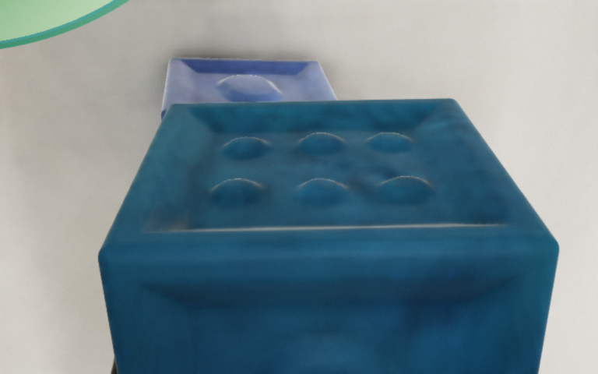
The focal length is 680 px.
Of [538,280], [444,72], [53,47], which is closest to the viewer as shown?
[538,280]

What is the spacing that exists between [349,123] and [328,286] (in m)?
0.045

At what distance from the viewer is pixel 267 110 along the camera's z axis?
0.121 meters

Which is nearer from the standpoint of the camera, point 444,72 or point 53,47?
point 53,47

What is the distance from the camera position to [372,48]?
248mm

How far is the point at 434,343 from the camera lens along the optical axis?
8.6 centimetres

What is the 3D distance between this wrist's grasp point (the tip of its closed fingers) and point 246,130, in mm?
40

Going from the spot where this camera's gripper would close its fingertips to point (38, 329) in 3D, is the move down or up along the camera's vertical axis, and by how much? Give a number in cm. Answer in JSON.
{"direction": "down", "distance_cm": 3.3}

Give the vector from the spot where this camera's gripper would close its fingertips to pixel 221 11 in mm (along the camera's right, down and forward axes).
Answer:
(-30, -89, 122)

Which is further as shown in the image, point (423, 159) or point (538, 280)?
point (423, 159)

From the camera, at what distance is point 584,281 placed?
311mm

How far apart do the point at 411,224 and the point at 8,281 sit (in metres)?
0.235

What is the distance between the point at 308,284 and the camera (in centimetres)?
8.0

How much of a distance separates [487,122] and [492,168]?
0.588 ft

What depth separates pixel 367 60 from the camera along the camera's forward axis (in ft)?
0.819

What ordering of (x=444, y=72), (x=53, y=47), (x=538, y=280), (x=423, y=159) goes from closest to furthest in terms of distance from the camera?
(x=538, y=280) → (x=423, y=159) → (x=53, y=47) → (x=444, y=72)

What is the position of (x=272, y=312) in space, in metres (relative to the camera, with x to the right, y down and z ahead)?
(-0.003, 0.016, 0.084)

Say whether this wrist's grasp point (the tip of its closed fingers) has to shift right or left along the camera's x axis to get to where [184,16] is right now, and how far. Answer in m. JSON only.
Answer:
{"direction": "left", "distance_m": 0.043}

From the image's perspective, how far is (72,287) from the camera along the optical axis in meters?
0.282

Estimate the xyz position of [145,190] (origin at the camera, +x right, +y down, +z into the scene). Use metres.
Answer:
(-0.021, 0.000, 0.091)

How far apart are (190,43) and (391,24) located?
72mm

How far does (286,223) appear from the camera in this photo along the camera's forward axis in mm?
88

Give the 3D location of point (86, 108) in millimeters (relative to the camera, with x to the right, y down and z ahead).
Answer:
(-78, -29, 246)

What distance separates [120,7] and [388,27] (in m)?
0.094

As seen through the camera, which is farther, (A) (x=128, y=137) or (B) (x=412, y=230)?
(A) (x=128, y=137)

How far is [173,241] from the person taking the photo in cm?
7.9

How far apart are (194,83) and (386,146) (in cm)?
12.7
